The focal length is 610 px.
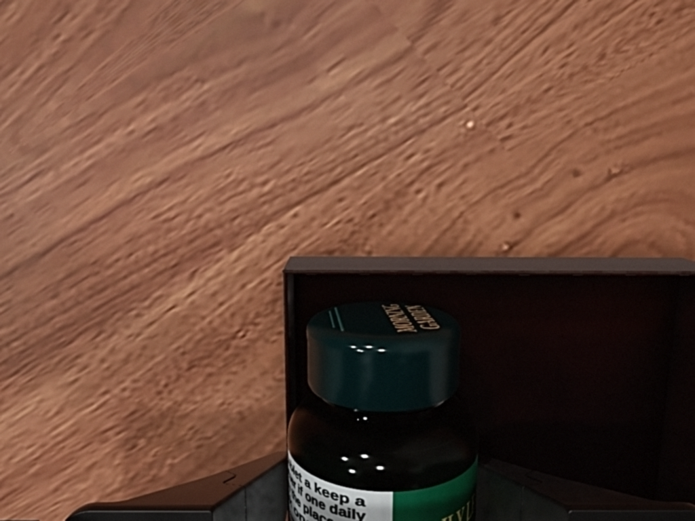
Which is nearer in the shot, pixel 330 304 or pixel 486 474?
pixel 486 474

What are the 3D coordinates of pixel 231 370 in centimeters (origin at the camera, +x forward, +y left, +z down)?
(20.7, 4.0, 3.7)

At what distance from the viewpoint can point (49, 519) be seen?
0.22m

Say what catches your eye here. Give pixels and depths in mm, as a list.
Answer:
- pill bottle (367, 365): 136 mm

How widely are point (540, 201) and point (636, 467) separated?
0.09 m

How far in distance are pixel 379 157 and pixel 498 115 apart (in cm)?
4.0

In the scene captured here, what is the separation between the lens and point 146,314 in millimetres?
204

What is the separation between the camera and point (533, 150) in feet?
0.64

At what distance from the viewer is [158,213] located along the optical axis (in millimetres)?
198

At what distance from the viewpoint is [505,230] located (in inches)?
7.83

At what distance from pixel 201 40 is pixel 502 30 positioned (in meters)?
0.09

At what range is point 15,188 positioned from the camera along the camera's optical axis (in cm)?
19.6

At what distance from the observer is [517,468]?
15.2 cm

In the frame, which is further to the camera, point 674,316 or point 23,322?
point 23,322

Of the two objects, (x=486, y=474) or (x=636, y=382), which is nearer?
(x=486, y=474)

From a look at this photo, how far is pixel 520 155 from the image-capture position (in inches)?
7.66

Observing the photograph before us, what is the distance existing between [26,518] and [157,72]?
6.42 inches

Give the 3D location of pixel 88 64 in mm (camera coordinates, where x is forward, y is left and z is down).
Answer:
(189, 81, -61)
